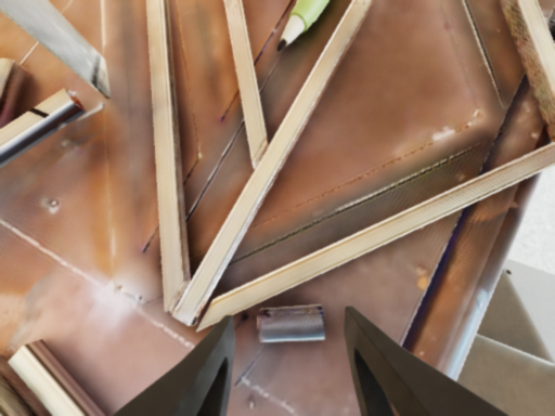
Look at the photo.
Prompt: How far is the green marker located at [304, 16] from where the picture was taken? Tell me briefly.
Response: About 6.8 inches from the camera.

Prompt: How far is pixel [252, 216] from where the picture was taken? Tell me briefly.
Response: About 6.1 inches from the camera.

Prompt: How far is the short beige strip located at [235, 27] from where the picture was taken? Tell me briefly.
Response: About 7.0 inches from the camera.

